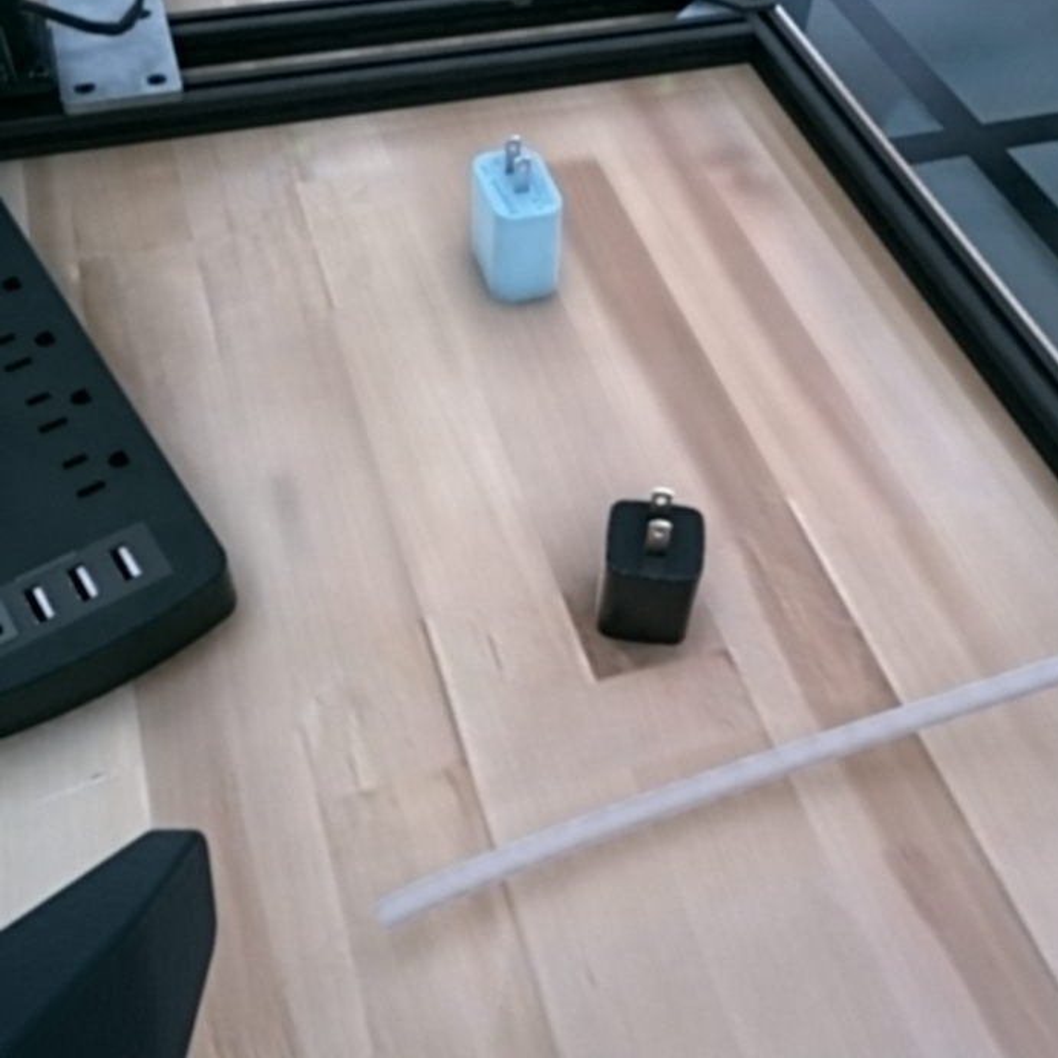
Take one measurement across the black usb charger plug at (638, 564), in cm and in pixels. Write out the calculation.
Real span ≈ 3.1 cm
Edges: (601, 559), (702, 573)
Span in the image = √((702 − 601)² + (573 − 559)²) = 102 px
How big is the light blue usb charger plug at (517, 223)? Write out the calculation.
Real span ≈ 6.4 cm
Edges: (517, 138), (517, 300)
Span in the image = 300 − 138 = 162 px
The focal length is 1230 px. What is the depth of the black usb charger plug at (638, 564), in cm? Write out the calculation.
Depth = focal length × real span / span in the image = 1230 × 3.1 / 102 = 37.4 cm
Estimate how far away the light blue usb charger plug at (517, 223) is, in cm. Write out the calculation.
Depth = focal length × real span / span in the image = 1230 × 6.4 / 162 = 48.6 cm
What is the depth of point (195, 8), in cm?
62.8
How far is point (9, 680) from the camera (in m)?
0.348
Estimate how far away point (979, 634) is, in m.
0.417
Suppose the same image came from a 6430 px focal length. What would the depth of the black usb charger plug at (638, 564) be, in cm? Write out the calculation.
Depth = focal length × real span / span in the image = 6430 × 3.1 / 102 = 195.4 cm
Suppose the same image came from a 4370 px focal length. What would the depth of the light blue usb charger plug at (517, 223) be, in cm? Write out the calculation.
Depth = focal length × real span / span in the image = 4370 × 6.4 / 162 = 172.6 cm
